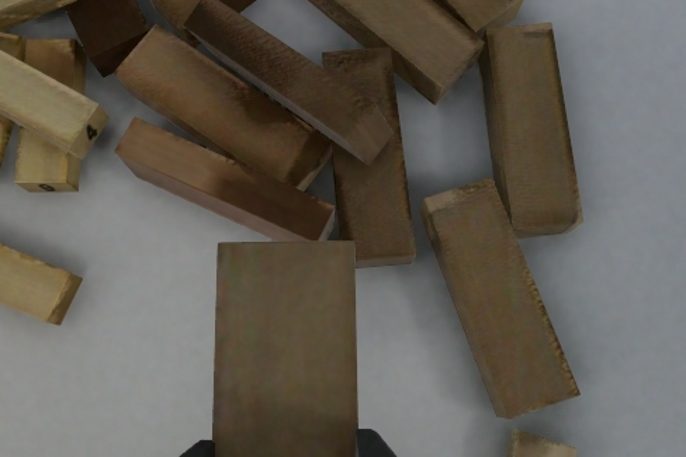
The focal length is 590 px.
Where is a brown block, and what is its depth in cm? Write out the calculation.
Pixel: (257, 433)
Edge pixels: (212, 407), (358, 408)
Span in pixels = sqrt((358 - 212)**2 + (408 - 407)**2) = 146 px
Actual span ~ 2.2 cm
Distance = focal length * actual span / span in pixels = 590 * 2.2 / 146 = 8.9 cm
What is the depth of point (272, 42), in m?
0.172
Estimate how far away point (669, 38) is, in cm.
20.7
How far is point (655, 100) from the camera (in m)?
0.202
